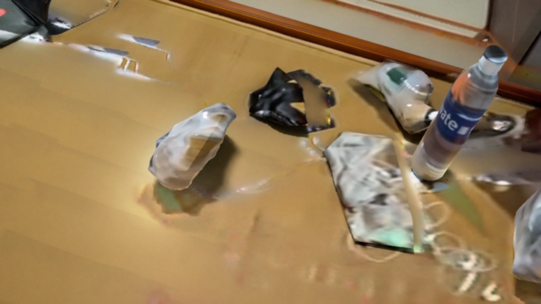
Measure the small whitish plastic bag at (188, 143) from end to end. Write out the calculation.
Physical span ≈ 19.8 cm
Edge pixels: (157, 180), (224, 102)
Span in pixels = √((224 − 157)² + (180 − 102)²) = 103 px
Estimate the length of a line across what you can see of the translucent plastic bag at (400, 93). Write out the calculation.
Physical span ≈ 10.5 cm
Edge pixels: (388, 106), (424, 72)
Span in pixels = √((424 − 388)² + (106 − 72)²) = 50 px
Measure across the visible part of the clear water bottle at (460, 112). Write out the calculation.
Physical span ≈ 6.9 cm
Edge pixels: (443, 101), (476, 123)
Span in pixels = √((476 − 443)² + (123 − 101)²) = 40 px
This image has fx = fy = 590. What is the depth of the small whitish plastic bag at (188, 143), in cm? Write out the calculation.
Distance from the camera = focal length × physical span / span in pixels = 590 × 19.8 / 103 = 113.4 cm
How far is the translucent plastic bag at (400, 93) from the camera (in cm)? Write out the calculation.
Distance from the camera = focal length × physical span / span in pixels = 590 × 10.5 / 50 = 123.9 cm
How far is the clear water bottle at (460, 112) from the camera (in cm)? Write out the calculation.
Distance from the camera = focal length × physical span / span in pixels = 590 × 6.9 / 40 = 101.8 cm
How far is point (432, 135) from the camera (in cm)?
109.7
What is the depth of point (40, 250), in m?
1.059
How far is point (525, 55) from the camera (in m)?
1.507
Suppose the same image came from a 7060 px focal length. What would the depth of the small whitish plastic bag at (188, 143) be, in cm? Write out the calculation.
Distance from the camera = focal length × physical span / span in pixels = 7060 × 19.8 / 103 = 1357.2 cm
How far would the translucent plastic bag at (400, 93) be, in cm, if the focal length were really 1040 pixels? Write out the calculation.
Distance from the camera = focal length × physical span / span in pixels = 1040 × 10.5 / 50 = 218.4 cm
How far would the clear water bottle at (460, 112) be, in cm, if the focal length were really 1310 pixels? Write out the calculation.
Distance from the camera = focal length × physical span / span in pixels = 1310 × 6.9 / 40 = 226.0 cm
